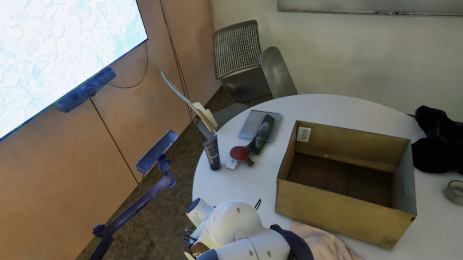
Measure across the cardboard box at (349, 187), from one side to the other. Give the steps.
Actual size ≈ 44.2 cm
Edges: (335, 232), (367, 131)
Size in the image = sqrt((367 - 335)^2 + (232 - 131)^2) = 106 px
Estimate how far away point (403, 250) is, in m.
1.008
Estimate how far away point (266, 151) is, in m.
1.444
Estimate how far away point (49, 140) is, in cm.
147.4
